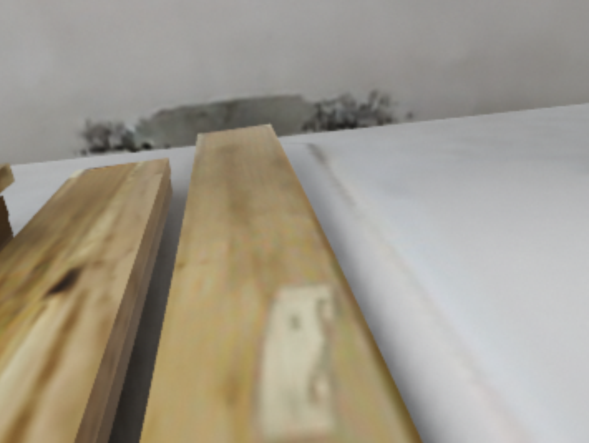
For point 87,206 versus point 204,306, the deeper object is point 87,206.
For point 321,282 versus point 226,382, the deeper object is point 321,282.
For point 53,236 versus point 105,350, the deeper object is point 53,236.
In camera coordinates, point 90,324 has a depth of 8.0 centimeters.
